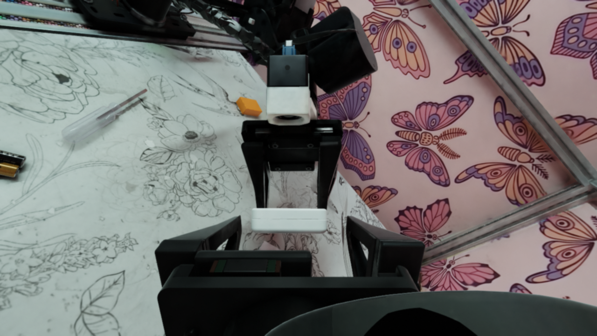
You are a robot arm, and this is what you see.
[INFO] distance from camera to the white remote control located at (277, 218): 0.177m.
[INFO] lens-to-battery located at (16, 160) distance: 0.229m.
[INFO] lens-to-screwdriver located at (95, 118) distance: 0.290m.
[INFO] d(the white remote control located at (277, 218), the battery located at (16, 160)): 0.234m.
[INFO] the surface at (245, 329) camera distance: 0.095m.
[INFO] farther item, the surface at (356, 201) vs the surface at (232, 311): The surface at (356, 201).
[INFO] the surface at (356, 201) to the screwdriver located at (95, 118) dist: 0.522m.
